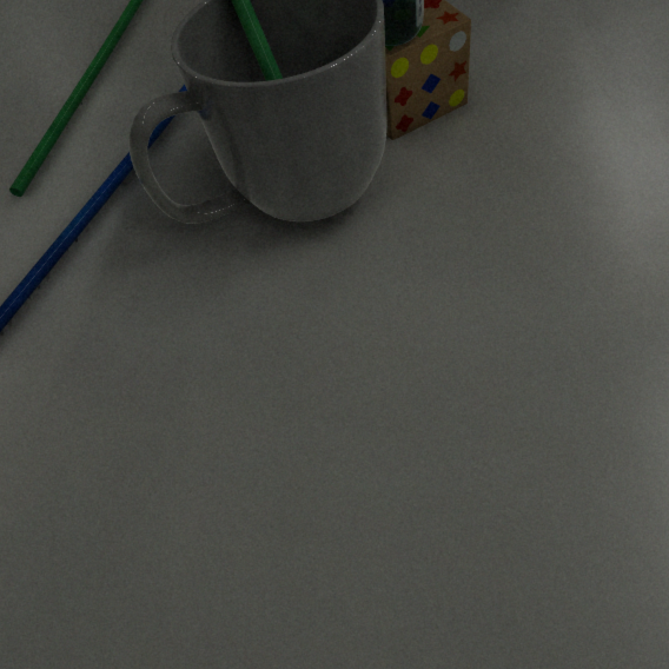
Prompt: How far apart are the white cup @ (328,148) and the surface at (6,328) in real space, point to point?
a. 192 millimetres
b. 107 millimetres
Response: a. 192 millimetres

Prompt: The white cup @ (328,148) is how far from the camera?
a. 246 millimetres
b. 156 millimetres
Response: a. 246 millimetres

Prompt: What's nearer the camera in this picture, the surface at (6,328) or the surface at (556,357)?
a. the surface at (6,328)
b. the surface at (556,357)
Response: b. the surface at (556,357)

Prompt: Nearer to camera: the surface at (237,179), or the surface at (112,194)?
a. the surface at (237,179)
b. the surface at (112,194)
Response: a. the surface at (237,179)

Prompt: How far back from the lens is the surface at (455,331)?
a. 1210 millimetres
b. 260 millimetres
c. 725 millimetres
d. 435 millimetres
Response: b. 260 millimetres

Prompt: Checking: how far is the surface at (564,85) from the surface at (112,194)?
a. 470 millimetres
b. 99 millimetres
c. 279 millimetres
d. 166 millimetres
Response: c. 279 millimetres

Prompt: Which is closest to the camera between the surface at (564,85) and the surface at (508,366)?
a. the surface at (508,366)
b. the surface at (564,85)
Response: a. the surface at (508,366)

